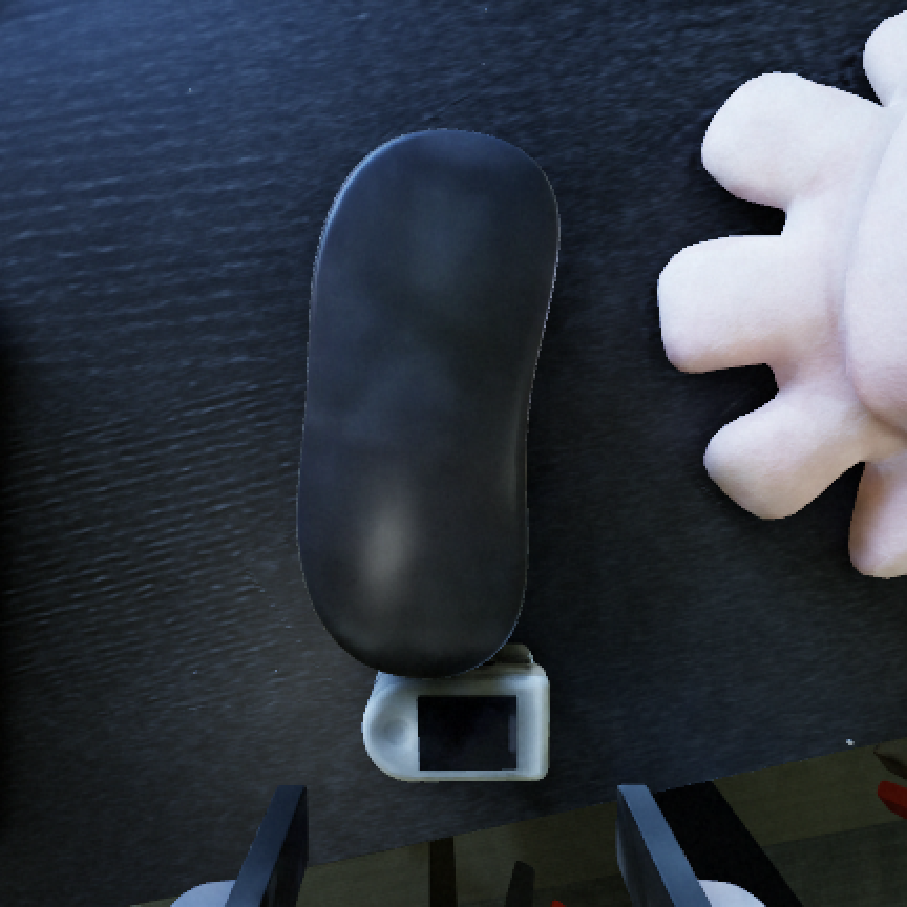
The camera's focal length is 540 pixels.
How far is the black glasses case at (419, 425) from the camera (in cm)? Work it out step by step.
Actual size ≈ 16.2 cm
Edge pixels: (395, 675), (448, 130)
Size in the image = √((448 - 395)² + (675 - 130)²) = 548 px
Distance from the camera = focal length × actual size / size in the image = 540 × 16.2 / 548 = 16.0 cm
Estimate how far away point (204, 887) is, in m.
0.109
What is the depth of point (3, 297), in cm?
19.9
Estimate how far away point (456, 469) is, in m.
0.159
